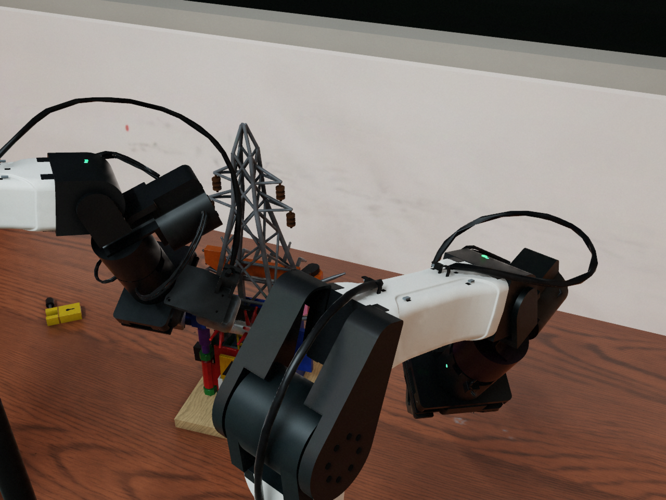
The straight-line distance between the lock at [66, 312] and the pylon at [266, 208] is 49.5 cm.
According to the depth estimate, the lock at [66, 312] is 129.1 cm from the camera.
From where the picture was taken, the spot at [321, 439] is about 47.5 cm away.
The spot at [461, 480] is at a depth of 100.6 cm.
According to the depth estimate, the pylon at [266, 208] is 98.4 cm from the camera.
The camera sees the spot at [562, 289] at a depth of 76.8 cm.
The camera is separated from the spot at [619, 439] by 106.3 cm.
